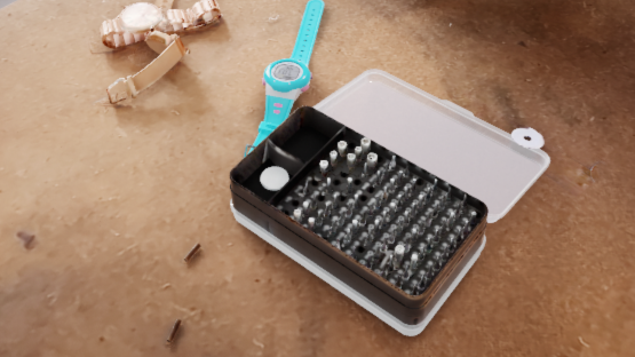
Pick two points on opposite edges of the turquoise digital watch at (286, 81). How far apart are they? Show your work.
Real span ≈ 3.8 cm
Edge pixels: (265, 68), (303, 92)
Apparent span = sqrt((303 - 265)^2 + (92 - 68)^2) = 45 px
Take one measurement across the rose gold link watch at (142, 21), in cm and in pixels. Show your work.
Real span ≈ 11.0 cm
Edge pixels: (100, 32), (217, 2)
Apparent span = sqrt((217 - 100)^2 + (32 - 2)^2) = 121 px
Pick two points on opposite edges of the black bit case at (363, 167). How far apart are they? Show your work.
Real span ≈ 17.0 cm
Edge pixels: (288, 116), (482, 249)
Apparent span = sqrt((482 - 288)^2 + (249 - 116)^2) = 235 px
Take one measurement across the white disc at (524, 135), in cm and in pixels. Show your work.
Real span ≈ 2.5 cm
Edge pixels: (513, 130), (543, 145)
Apparent span = sqrt((543 - 513)^2 + (145 - 130)^2) = 34 px
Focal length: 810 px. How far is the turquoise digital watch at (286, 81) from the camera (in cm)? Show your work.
Depth = focal length * real span / apparent span = 810 * 3.8 / 45 = 68.4 cm
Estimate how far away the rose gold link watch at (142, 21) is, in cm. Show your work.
Depth = focal length * real span / apparent span = 810 * 11.0 / 121 = 73.6 cm
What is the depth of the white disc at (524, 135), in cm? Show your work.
Depth = focal length * real span / apparent span = 810 * 2.5 / 34 = 59.6 cm
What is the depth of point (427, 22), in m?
0.743
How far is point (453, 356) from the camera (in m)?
0.516
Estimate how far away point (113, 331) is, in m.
0.543
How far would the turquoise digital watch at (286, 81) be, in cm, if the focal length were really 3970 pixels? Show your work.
Depth = focal length * real span / apparent span = 3970 * 3.8 / 45 = 335.2 cm
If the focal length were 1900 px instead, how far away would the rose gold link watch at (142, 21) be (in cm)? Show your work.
Depth = focal length * real span / apparent span = 1900 * 11.0 / 121 = 172.7 cm
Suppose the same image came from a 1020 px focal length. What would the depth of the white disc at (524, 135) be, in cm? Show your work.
Depth = focal length * real span / apparent span = 1020 * 2.5 / 34 = 75.0 cm
